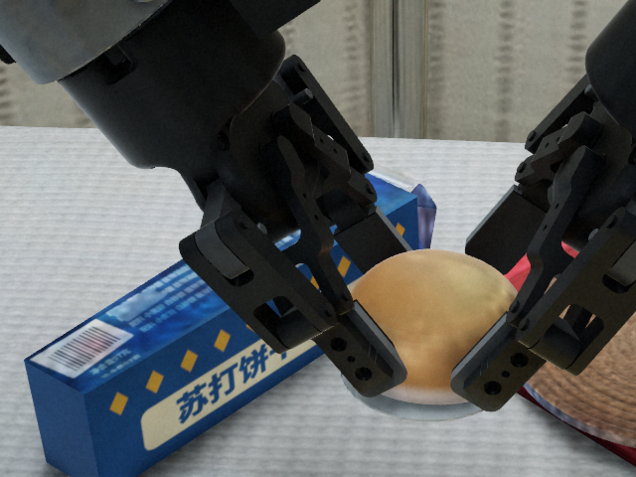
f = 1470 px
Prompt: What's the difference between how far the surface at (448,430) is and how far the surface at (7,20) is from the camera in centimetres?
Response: Approximately 17 centimetres.

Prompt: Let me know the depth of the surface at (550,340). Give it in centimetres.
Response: It's 50 centimetres away.

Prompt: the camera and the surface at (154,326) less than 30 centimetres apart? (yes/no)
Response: No

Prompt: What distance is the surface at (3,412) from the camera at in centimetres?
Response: I'd say 70 centimetres.

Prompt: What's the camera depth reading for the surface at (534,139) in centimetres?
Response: Around 61 centimetres.

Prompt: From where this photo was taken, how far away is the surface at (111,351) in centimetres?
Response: 64 centimetres or so.

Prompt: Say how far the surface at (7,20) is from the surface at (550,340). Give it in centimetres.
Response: I'd say 21 centimetres.

